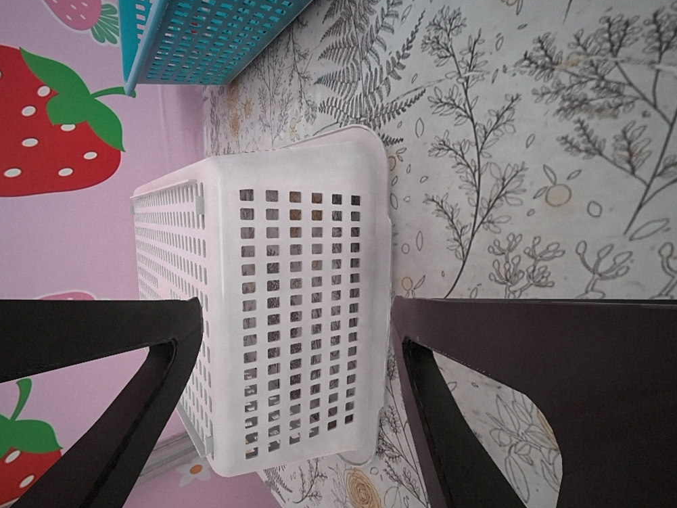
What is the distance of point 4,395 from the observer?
355mm

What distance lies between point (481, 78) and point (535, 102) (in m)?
0.031

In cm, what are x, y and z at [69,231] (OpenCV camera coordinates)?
(-36.1, -3.1, 38.5)

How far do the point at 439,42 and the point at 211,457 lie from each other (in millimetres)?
280

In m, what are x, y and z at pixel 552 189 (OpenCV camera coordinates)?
(0.093, -0.028, 0.126)

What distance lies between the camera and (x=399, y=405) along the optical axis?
0.196 m

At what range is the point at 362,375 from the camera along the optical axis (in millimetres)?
208

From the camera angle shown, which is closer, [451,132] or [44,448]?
[451,132]

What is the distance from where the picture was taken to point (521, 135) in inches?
5.27

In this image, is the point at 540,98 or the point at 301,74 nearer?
the point at 540,98

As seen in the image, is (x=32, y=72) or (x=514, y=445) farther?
(x=32, y=72)

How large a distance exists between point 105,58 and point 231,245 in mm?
439

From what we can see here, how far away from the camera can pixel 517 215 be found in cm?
13.7

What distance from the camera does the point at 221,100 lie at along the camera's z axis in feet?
1.259

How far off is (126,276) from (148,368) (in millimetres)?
452

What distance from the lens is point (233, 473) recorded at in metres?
0.174

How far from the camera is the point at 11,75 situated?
0.339m
